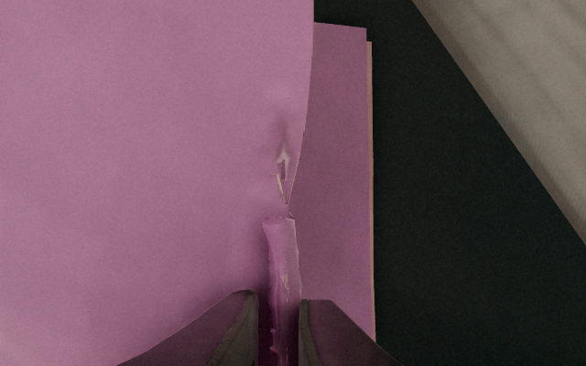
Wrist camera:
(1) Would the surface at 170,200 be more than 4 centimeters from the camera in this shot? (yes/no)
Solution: Yes
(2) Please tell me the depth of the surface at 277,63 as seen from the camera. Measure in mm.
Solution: 104 millimeters
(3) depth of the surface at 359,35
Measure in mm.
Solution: 272 millimeters
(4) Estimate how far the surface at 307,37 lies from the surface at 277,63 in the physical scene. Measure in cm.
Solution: 0.8 centimeters
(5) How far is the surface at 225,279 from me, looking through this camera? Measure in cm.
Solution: 9.6 centimeters
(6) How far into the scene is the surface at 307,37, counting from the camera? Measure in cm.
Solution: 10.6 centimeters
